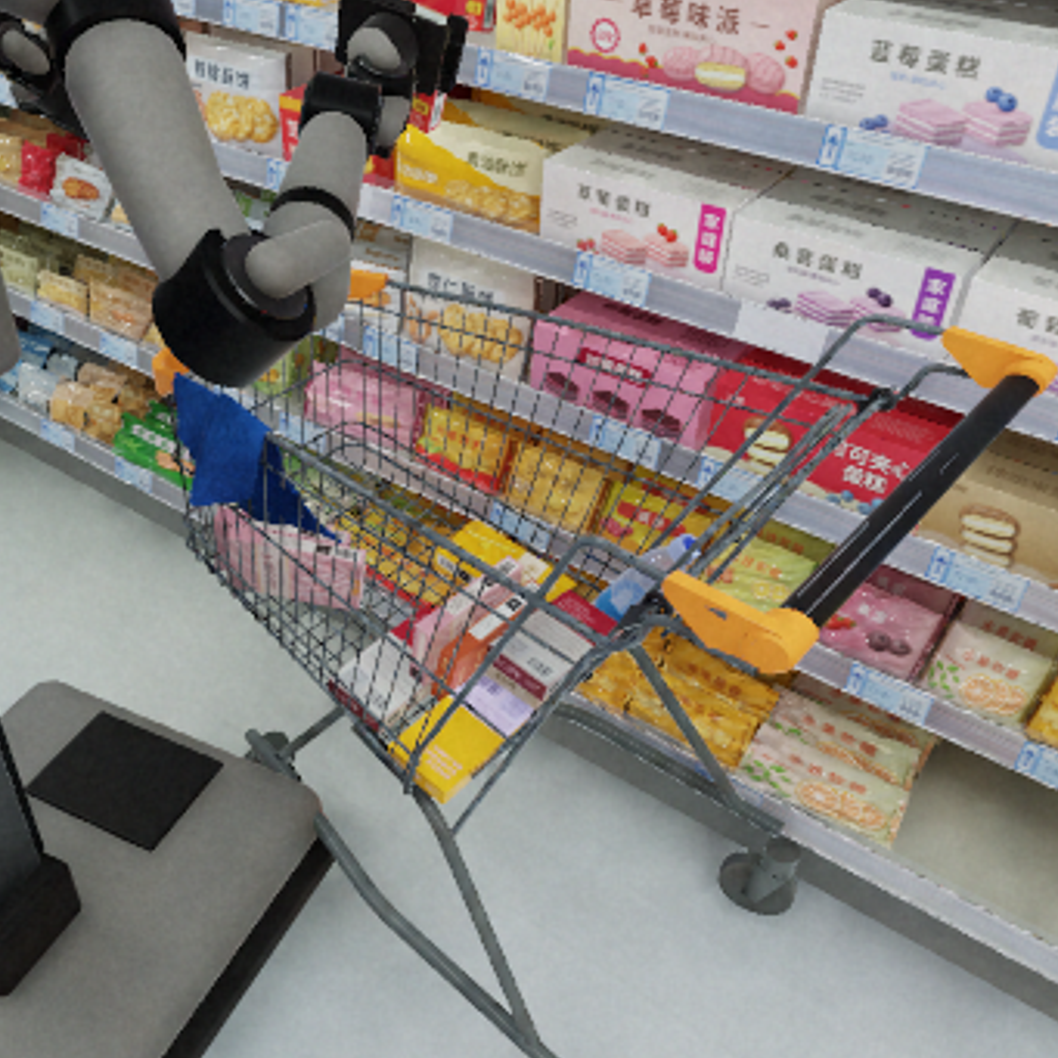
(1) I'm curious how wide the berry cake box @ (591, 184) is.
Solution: About 94mm.
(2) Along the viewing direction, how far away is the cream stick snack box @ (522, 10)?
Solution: About 1193mm.
